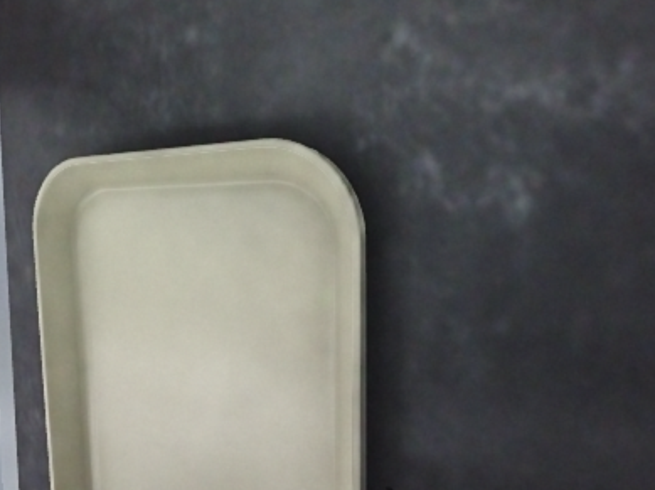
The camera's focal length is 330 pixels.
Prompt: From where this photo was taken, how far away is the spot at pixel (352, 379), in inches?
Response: Around 4.4 in.

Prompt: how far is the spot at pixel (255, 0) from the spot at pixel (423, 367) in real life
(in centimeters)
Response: Around 15.7 cm.

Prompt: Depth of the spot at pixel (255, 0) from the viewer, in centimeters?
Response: Around 13.4 cm.

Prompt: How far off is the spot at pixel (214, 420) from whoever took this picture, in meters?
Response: Around 0.155 m.

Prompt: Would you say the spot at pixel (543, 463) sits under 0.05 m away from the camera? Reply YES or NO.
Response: NO.

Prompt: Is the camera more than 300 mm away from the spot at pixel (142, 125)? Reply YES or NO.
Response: NO.

